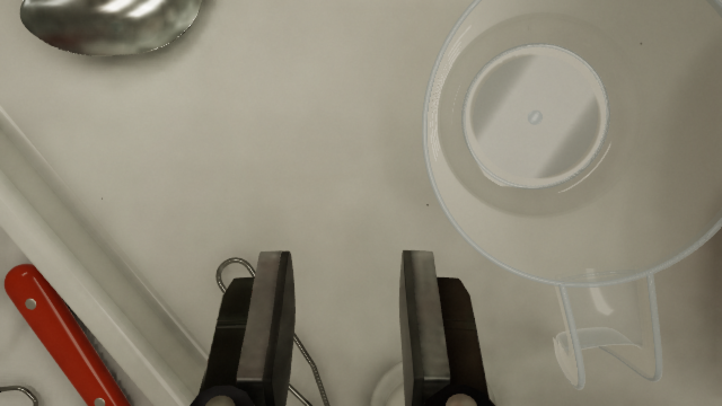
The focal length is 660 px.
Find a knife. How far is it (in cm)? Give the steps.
Pixel: (42, 307)
Endpoints: (48, 352), (81, 329)
Size in the image = √((81 − 48)² + (352 − 329)²) = 40 px
Real size ≈ 1.7 cm
Depth = focal length × real size / size in the image = 660 × 1.7 / 40 = 28.1 cm
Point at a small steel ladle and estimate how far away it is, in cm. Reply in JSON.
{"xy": [322, 391], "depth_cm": 26.8}
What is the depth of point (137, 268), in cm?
27.1
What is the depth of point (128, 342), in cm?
24.9
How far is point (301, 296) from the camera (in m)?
0.266
